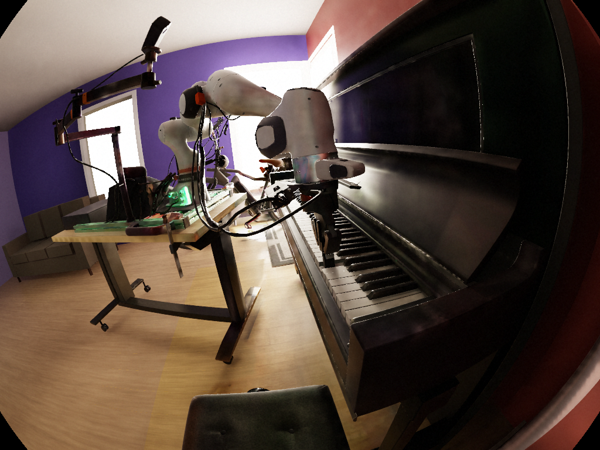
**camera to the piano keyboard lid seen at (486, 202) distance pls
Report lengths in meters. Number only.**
0.305

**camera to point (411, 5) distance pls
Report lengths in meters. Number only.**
0.747

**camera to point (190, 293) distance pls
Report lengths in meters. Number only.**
1.720

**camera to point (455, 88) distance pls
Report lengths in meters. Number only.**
0.375

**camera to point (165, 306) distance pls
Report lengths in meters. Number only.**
1.317

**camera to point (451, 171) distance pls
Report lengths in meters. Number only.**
0.389

